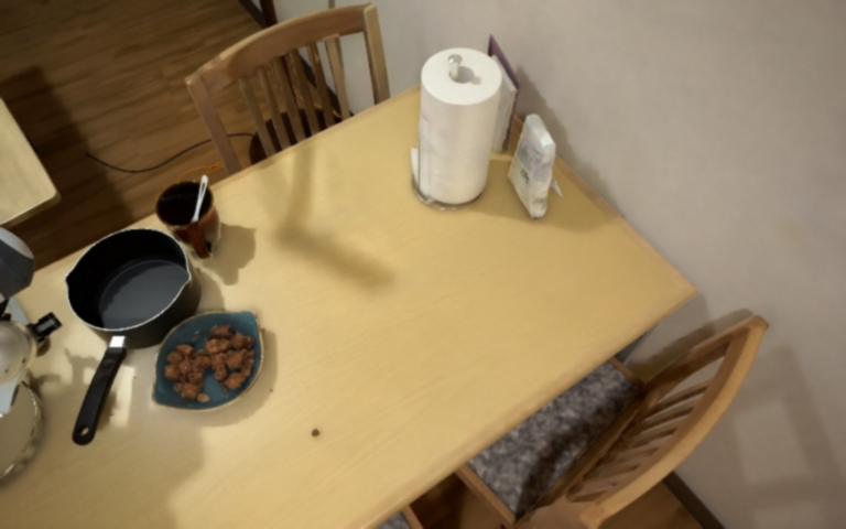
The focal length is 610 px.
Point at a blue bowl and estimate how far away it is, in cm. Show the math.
Location: (167, 397)
Endpoints: (154, 361), (263, 361)
Size in pixels = 263 - 154 = 109 px
True size ≈ 18.6 cm
Distance = focal length * true size / size in pixels = 610 * 18.6 / 109 = 104.1 cm
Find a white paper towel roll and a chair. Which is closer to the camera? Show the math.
White paper towel roll: pixel (458, 136), depth ≈ 106.9 cm
Chair: pixel (521, 451), depth ≈ 132.1 cm
Comparison: 106.9 < 132.1
Closer: white paper towel roll
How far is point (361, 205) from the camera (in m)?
1.249
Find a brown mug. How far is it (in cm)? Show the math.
Location: (182, 195)
Endpoints: (168, 186), (217, 242)
Size in pixels = sqrt((217 - 168)^2 + (242 - 186)^2) = 74 px
True size ≈ 13.6 cm
Distance = focal length * true size / size in pixels = 610 * 13.6 / 74 = 112.1 cm
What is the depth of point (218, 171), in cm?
227.9
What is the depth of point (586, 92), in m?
1.157
